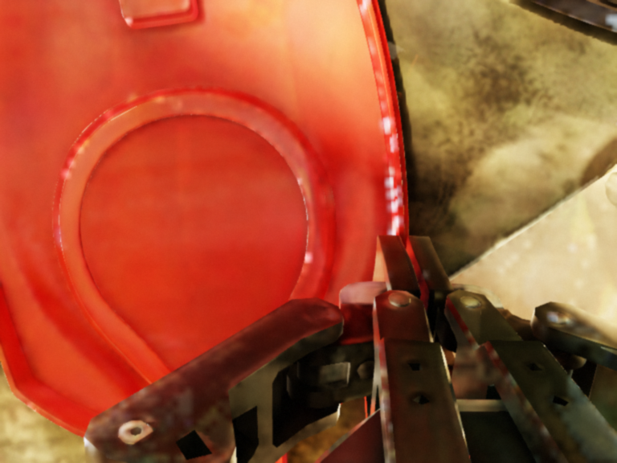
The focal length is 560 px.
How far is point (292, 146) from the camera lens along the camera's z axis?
178 mm

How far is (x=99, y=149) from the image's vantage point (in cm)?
17.7

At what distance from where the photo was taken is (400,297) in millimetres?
127

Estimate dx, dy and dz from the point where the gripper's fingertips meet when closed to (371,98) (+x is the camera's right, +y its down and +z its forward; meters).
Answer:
(-0.008, -0.053, 0.004)

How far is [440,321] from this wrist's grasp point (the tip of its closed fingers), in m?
0.04

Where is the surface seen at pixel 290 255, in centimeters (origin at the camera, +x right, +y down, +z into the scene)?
(-0.6, 0.8, 18.2)

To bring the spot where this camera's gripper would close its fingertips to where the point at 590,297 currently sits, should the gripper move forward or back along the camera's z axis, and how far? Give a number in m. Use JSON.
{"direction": "forward", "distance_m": 0.020}

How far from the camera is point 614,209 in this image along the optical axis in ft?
0.62

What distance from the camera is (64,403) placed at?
0.583ft

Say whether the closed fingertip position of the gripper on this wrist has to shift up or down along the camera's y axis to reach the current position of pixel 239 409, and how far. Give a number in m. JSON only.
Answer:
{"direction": "down", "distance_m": 0.020}

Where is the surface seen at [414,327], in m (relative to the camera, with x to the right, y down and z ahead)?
(0.022, 0.020, 0.116)

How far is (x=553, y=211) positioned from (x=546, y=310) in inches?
2.90

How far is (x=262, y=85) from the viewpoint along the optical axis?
0.18 meters

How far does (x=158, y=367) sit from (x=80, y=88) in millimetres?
92

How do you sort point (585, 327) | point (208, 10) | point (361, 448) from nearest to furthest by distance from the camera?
point (361, 448) < point (585, 327) < point (208, 10)

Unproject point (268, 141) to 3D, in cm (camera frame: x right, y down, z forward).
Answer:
(-1.3, -2.8, 17.8)

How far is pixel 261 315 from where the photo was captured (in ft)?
0.60

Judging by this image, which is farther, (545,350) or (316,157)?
(316,157)

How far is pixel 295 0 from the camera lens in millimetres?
174

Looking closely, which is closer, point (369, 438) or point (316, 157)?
point (369, 438)

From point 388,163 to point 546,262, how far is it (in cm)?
6.5

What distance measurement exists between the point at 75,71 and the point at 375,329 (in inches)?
5.02

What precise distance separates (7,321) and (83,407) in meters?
0.04

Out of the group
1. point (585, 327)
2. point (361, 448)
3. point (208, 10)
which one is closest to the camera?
point (361, 448)

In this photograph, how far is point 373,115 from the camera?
0.18 metres

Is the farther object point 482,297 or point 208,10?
point 208,10

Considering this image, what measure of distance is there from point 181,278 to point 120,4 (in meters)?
0.09
